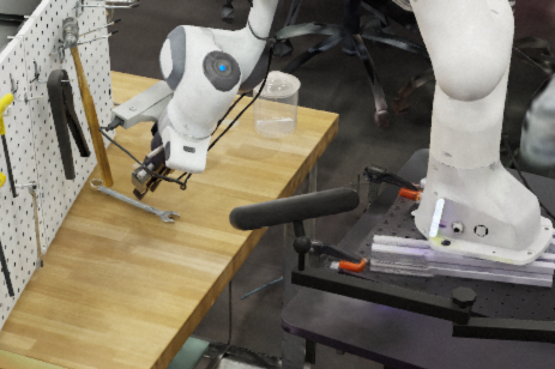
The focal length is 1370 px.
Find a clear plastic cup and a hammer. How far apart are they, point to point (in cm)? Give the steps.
Clear plastic cup: pixel (279, 122), depth ≈ 263.5 cm
Hammer: pixel (68, 32), depth ≈ 226.6 cm
Gap in the image plane ≈ 39.8 cm
Depth gap = 263.5 - 226.6 = 36.9 cm
Total distance = √(gap in the image plane² + depth gap²) = √(39.8² + 36.9²) = 54.3 cm
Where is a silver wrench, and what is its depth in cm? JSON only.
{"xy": [164, 219], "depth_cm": 241.8}
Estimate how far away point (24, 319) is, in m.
2.20
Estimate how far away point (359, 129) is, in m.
4.16
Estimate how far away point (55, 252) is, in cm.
235.9
